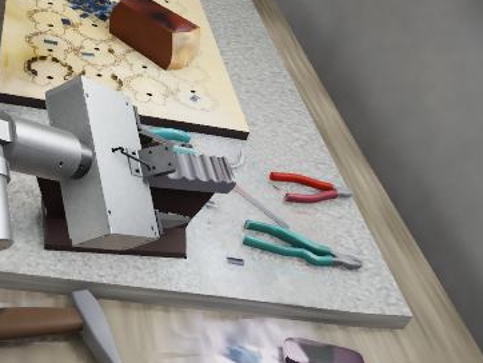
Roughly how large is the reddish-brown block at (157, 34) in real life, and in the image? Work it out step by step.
Physical span ~ 17.4 cm
Edge pixels: (113, 9), (195, 56)
Span in the image = sqrt((195 - 113)**2 + (56 - 9)**2) = 95 px
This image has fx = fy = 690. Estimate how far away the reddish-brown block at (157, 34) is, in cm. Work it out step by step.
Depth = focal length * physical span / span in the image = 690 * 17.4 / 95 = 126.4 cm
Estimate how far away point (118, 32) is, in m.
1.28
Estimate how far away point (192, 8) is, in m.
1.50
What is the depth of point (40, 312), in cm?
75.7
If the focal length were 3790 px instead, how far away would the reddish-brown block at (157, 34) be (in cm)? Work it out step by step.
Depth = focal length * physical span / span in the image = 3790 * 17.4 / 95 = 694.2 cm
